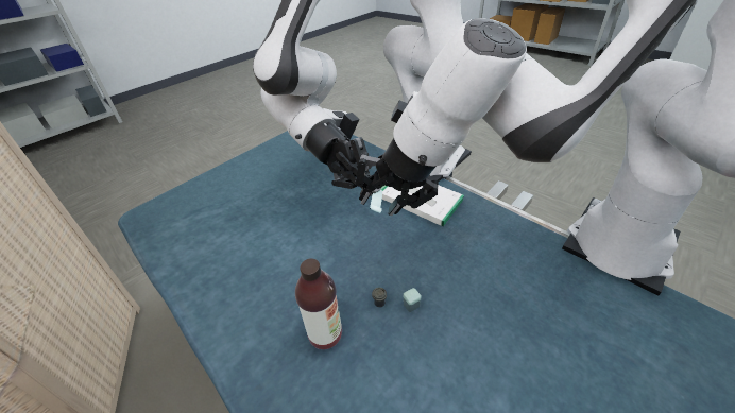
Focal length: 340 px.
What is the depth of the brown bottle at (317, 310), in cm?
54.2
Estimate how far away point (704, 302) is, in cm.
138.8
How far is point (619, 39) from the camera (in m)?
0.372
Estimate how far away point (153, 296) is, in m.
1.591
